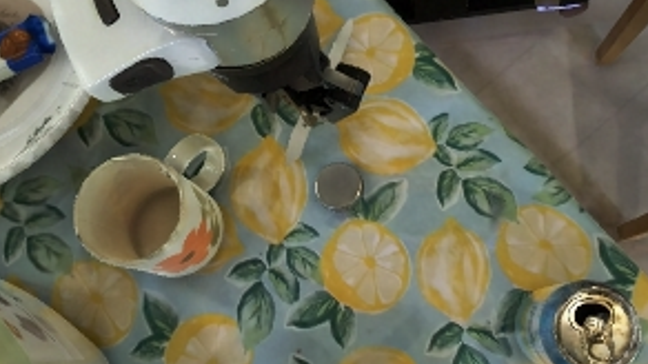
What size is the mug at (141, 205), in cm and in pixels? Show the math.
Real span ≈ 11.0 cm
Opposite edges: (73, 205), (217, 205)
Apparent span = 217 − 73 = 144 px
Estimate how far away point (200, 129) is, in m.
0.555
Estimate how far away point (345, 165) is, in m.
0.527
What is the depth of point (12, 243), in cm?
54.4
